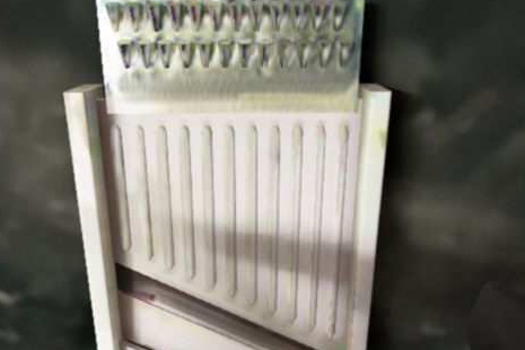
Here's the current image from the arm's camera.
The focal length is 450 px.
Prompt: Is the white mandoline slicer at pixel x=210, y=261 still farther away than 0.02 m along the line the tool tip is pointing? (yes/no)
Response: Yes

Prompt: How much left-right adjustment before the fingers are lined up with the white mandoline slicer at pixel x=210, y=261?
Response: Left 0.005 m

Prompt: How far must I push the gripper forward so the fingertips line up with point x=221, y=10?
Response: 0.062 m

